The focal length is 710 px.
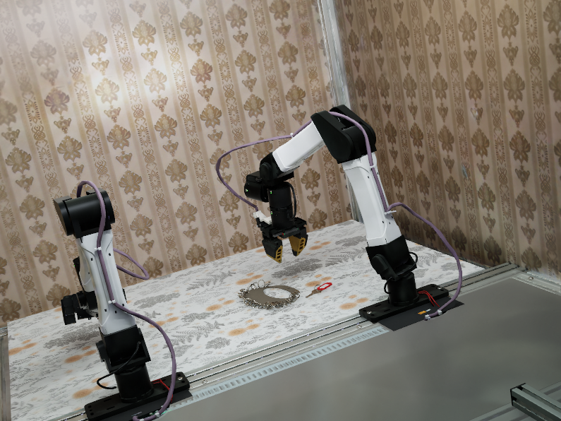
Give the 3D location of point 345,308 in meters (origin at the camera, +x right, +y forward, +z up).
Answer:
(0.149, 1.626, -0.225)

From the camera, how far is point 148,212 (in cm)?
213.4

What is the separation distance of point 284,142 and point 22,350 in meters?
0.994

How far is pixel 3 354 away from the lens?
182.6 cm

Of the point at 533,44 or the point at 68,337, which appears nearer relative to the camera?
the point at 533,44

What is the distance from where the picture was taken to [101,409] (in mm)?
1345

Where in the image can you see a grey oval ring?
(250,297)

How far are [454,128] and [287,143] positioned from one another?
17.34 inches

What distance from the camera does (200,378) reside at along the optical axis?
1.426 meters

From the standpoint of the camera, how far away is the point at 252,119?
2208 mm

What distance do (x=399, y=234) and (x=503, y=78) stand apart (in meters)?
0.409

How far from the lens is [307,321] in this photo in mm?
1593

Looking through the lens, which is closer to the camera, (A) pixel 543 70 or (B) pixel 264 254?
(A) pixel 543 70

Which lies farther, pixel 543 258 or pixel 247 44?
pixel 247 44

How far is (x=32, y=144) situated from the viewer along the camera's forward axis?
198.5cm

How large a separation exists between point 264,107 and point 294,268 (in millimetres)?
548

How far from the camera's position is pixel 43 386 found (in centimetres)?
152.6

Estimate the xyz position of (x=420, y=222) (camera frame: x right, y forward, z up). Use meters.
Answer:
(0.406, 2.051, -0.036)
